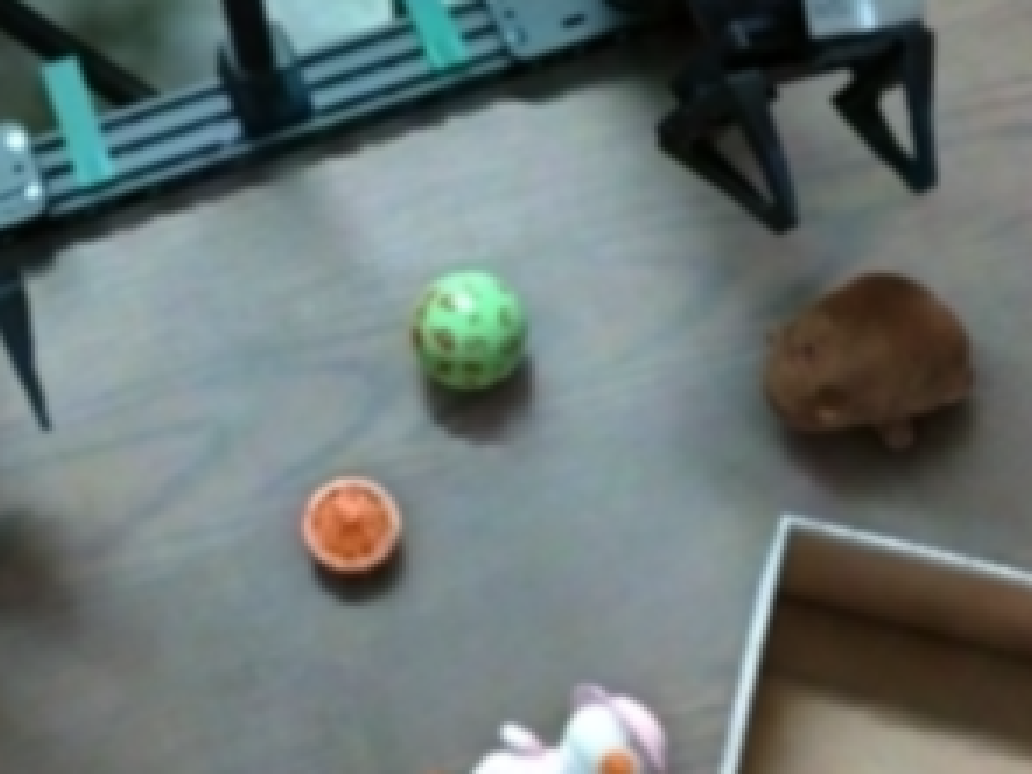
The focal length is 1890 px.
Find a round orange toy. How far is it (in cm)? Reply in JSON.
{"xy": [365, 541], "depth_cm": 103.4}
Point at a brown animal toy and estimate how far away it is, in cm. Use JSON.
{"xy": [886, 334], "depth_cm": 100.0}
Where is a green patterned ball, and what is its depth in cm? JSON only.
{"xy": [481, 327], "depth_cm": 104.5}
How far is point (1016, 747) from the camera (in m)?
0.97
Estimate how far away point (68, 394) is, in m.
1.12
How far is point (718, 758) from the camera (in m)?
0.98
